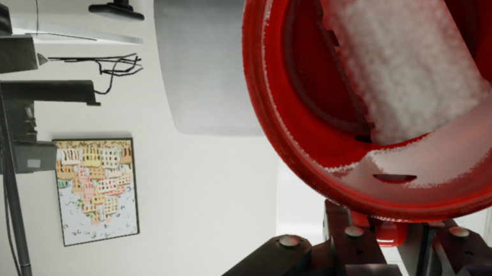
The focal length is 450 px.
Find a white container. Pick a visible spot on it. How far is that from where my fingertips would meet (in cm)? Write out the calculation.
Where the fingertips would meet: at (375, 207), depth ≈ 16.9 cm
White container: at (407, 76), depth ≈ 14.4 cm
Forward = object depth − fingertip depth = 14.4 − 16.9 = -2.5 cm
Right of the fingertips ≈ 0.5 cm
Down from the fingertips ≈ -4.3 cm
Distance = √(forward² + right² + down²) = √((-2.5)² + 0.5² + (-4.3)²) = 5.0 cm
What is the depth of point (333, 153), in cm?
14.8
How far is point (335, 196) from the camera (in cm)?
11.9
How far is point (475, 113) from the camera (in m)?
0.159
